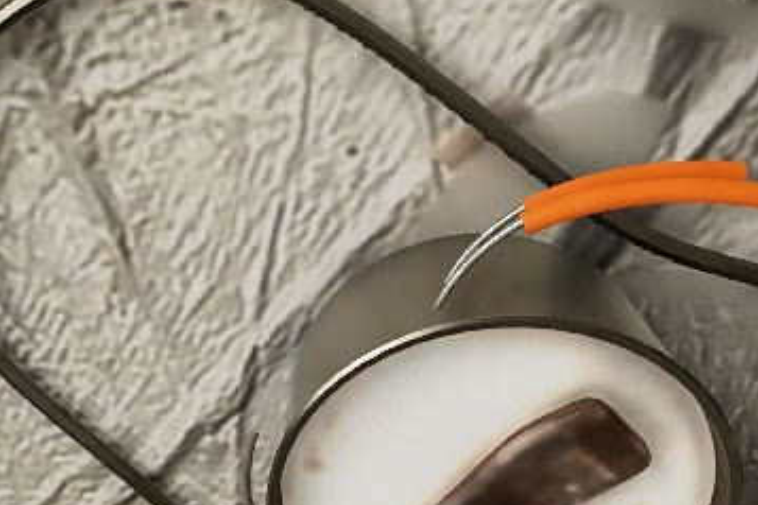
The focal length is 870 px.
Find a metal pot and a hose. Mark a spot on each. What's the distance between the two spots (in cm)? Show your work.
Metal pot: at (379, 399), depth ≈ 23.3 cm
Hose: at (417, 68), depth ≈ 23.8 cm
Offset in the image plane ≈ 9.1 cm
Depth offset = 23.8 - 23.3 = 0.5 cm
Distance = sqrt(offset in the image plane^2 + depth offset^2) = sqrt(9.1^2 + 0.5^2) = 9.1 cm
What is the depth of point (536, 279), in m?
0.235
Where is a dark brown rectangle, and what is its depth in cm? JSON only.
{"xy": [557, 472], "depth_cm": 23.4}
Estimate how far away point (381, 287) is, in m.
0.253
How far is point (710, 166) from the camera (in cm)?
20.7
